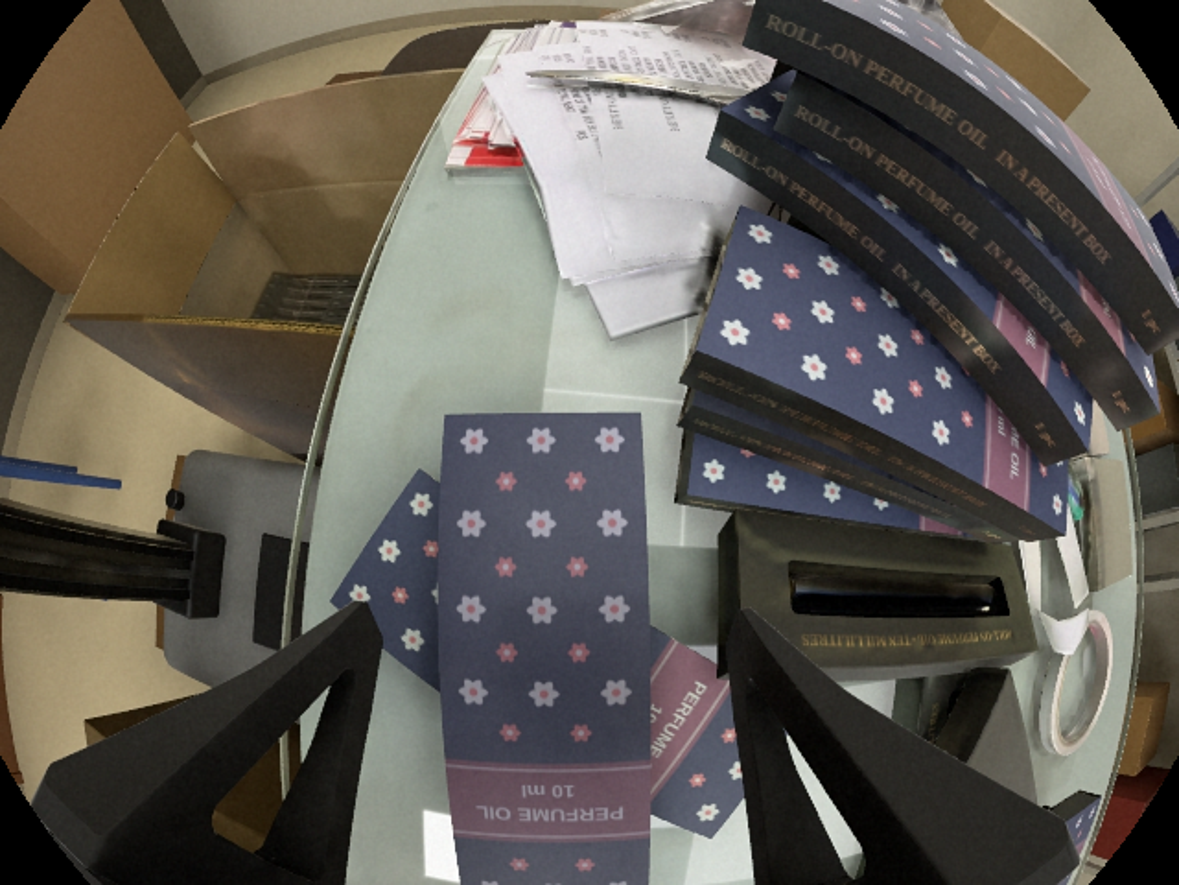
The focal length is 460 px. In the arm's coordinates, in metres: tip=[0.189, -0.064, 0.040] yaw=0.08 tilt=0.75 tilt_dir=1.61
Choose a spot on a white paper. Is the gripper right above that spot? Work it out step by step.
White paper: pixel (623, 310)
Going straight down, the gripper lands at: (553, 617)
Error right in the picture ≈ 0.027 m
Error up in the picture ≈ 0.123 m
Picture right, in the arm's axes = (cos(yaw), sin(yaw)) = (cos(0.08), sin(0.08)) = (0.997, 0.080)
Picture up, in the arm's axes = (-sin(yaw), cos(yaw)) = (-0.080, 0.997)
Move = error right * picture right + error up * picture up = 0.027 * (0.997, 0.080) + 0.123 * (-0.080, 0.997) = (0.017, 0.125) m
Target = tip + move = (0.189, -0.064) + (0.017, 0.125) = (0.206, 0.061) m
Distance to move = sqrt(0.017^2 + 0.125^2) = 0.126 m
Lined up (within 0.02 m)? 0.126 >= 0.02, so no
